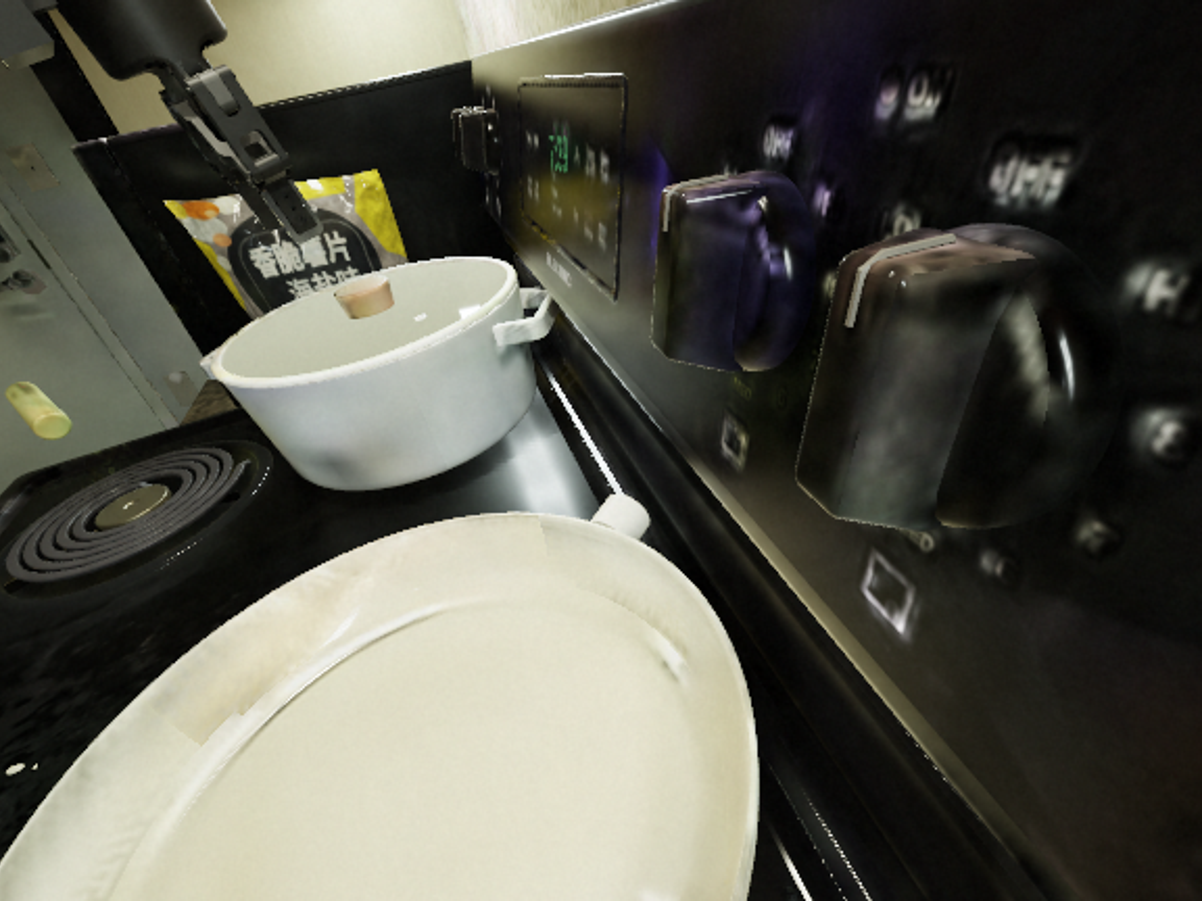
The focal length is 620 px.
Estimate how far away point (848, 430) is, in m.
0.10
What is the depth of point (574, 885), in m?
0.23
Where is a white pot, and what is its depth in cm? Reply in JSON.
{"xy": [397, 447], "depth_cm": 46.4}
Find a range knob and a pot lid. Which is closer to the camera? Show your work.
Range knob: pixel (712, 257), depth ~ 15.1 cm
Pot lid: pixel (378, 330), depth ~ 47.5 cm
Depths: 15.1 < 47.5
Closer to the camera: range knob
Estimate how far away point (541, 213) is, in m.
0.41
